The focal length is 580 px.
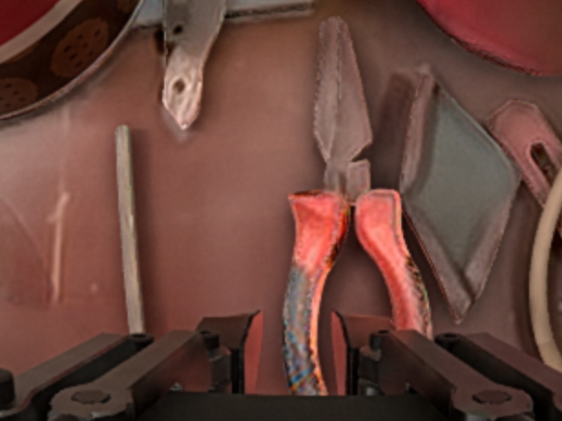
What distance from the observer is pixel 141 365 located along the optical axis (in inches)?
3.36

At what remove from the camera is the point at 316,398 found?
8.9 cm

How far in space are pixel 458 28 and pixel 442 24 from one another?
0.010 meters

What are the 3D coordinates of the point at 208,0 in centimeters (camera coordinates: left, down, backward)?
(3.1, -8.8, -23.2)

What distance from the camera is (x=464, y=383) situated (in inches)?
2.98

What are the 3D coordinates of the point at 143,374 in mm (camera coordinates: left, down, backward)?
(20, 24, -81)

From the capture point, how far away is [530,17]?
0.599 feet

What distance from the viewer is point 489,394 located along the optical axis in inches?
2.78

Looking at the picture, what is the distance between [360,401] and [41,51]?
173 mm

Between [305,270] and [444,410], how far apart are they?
0.401 feet

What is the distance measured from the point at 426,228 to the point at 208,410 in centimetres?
14.5

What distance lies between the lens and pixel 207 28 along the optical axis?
229mm

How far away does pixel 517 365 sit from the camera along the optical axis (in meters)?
0.081

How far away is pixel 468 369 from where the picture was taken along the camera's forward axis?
82mm
